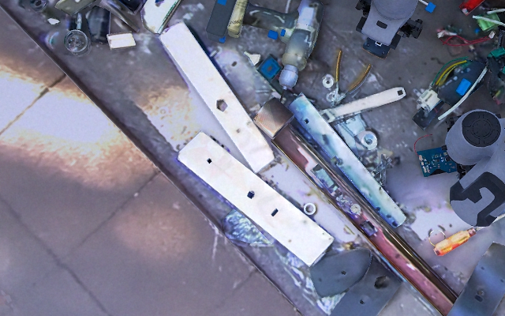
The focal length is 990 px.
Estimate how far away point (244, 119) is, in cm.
219.9
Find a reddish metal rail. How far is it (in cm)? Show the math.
Location: (422, 274)
Endpoints: (356, 229), (375, 210)
Size in the image = sqrt((375 - 356)**2 + (229 - 210)**2) = 27 px
Actual size ~ 5.8 cm
Depth = focal length * actual size / size in the image = 990 * 5.8 / 27 = 212.7 cm
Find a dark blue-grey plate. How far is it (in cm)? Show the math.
Location: (330, 279)
Endpoints: (310, 280), (371, 260)
Size in the image = sqrt((371 - 310)**2 + (280 - 260)**2) = 64 px
Actual size ~ 13.9 cm
Depth = focal length * actual size / size in the image = 990 * 13.9 / 64 = 215.0 cm
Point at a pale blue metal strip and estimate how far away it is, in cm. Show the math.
Location: (302, 110)
Endpoints: (293, 99), (399, 225)
Size in the image = sqrt((399 - 293)**2 + (225 - 99)**2) = 165 px
Actual size ~ 36.1 cm
Depth = focal length * actual size / size in the image = 990 * 36.1 / 165 = 216.6 cm
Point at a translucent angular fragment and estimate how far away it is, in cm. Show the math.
Location: (241, 233)
Endpoints: (238, 240), (254, 224)
Size in the image = sqrt((254 - 238)**2 + (240 - 224)**2) = 23 px
Actual size ~ 4.9 cm
Depth = focal length * actual size / size in the image = 990 * 4.9 / 23 = 210.9 cm
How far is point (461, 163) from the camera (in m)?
1.943
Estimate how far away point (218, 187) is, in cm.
217.7
